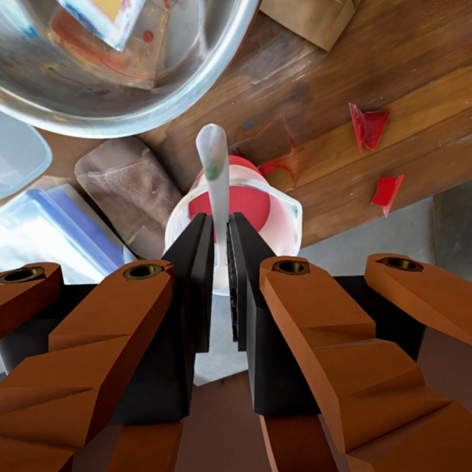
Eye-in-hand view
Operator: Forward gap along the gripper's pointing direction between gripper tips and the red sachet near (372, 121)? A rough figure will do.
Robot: Around 7 inches to go.
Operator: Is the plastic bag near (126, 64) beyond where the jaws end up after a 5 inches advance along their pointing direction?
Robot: Yep
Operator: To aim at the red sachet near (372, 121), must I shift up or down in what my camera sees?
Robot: I'd say up.
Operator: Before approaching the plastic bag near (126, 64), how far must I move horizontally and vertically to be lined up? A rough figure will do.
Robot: Roughly 4 inches to the left and 5 inches up.
